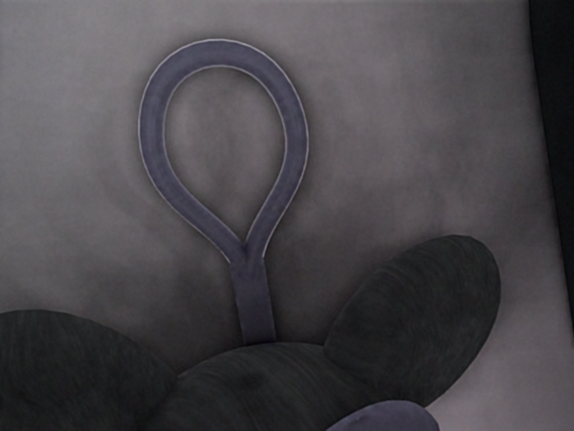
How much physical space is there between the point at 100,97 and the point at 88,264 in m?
0.035

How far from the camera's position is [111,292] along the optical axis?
0.080 metres

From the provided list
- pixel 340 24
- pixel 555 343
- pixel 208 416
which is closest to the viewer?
pixel 208 416

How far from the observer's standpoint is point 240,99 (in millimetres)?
72

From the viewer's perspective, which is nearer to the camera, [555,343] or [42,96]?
[42,96]

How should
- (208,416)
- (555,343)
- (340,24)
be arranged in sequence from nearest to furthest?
(208,416) → (340,24) → (555,343)

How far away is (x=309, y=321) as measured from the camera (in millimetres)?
85

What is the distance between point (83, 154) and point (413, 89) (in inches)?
2.68

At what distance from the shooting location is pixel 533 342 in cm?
9.1

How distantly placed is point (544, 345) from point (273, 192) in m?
0.082

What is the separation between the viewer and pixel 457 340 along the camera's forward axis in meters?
0.056

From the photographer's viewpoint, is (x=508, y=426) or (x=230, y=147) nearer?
(x=230, y=147)

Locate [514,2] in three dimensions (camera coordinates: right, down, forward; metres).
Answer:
(0.045, -0.042, 0.072)

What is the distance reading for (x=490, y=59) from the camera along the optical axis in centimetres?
7.4

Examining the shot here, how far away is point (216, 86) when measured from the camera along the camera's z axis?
0.071 meters

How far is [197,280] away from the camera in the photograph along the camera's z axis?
0.081m

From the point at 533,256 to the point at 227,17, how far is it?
0.281 feet

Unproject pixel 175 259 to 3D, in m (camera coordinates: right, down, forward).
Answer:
(-0.024, 0.010, 0.079)

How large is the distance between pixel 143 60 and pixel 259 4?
0.025 metres

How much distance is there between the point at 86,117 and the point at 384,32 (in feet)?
0.199

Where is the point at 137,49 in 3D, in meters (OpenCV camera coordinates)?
(-0.028, -0.032, 0.069)

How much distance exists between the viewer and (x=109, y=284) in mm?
79

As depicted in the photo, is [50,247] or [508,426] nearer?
[50,247]
